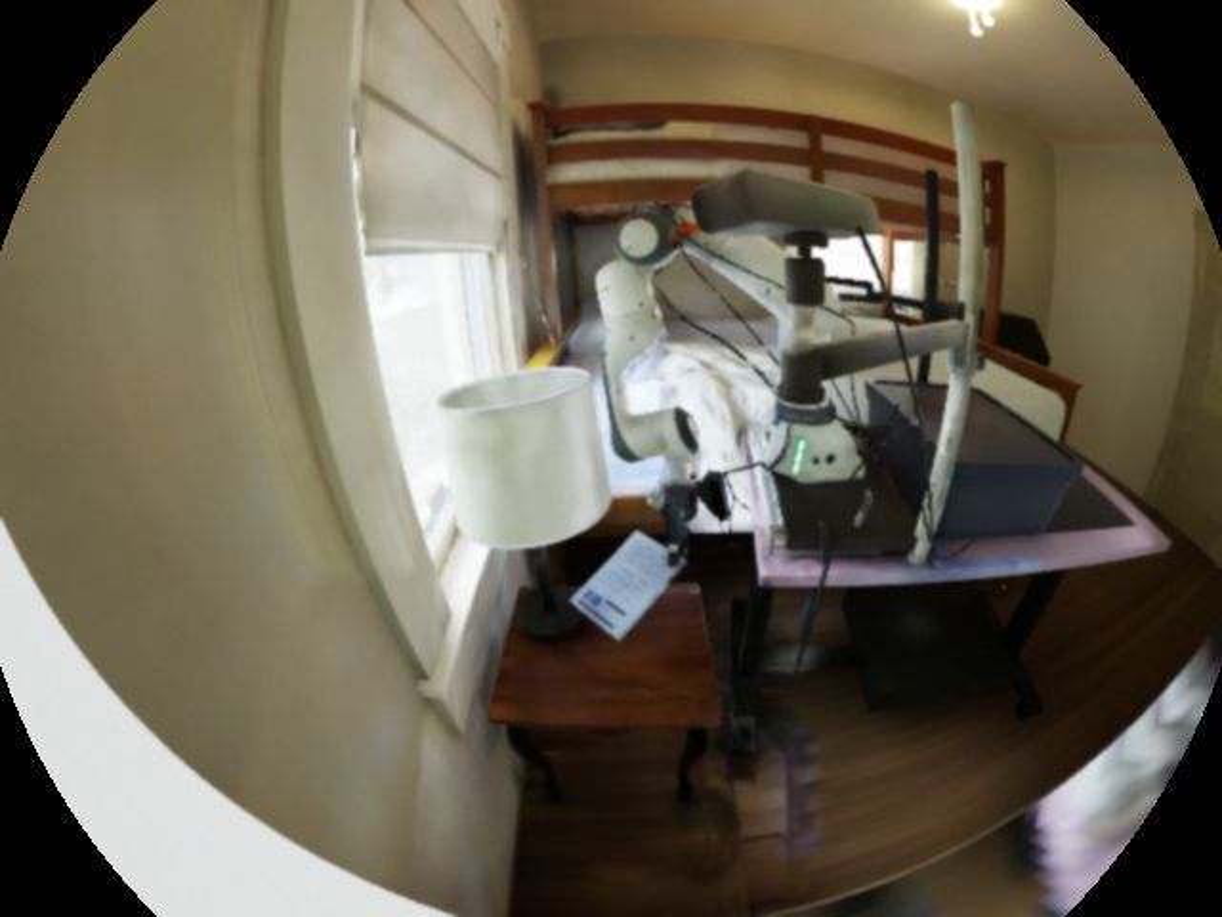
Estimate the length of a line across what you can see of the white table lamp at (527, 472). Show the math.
Actual size ≈ 53.7 cm
Endpoints: (510, 372), (556, 643)
Size in pixels = √((556 - 510)² + (643 - 372)²) = 275 px
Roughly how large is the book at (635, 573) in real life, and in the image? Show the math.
Actual size ≈ 19.8 cm
Endpoints: (593, 621), (662, 544)
Size in pixels = √((662 - 593)² + (621 - 544)²) = 103 px
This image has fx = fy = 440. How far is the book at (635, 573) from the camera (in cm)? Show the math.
Depth = focal length · actual size / size in pixels = 440 · 19.8 / 103 = 84.6 cm
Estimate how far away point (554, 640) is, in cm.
83.4
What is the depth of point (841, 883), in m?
0.603
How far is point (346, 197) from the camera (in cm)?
38.0
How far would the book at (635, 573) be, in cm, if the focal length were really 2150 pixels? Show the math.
Depth = focal length · actual size / size in pixels = 2150 · 19.8 / 103 = 413.3 cm
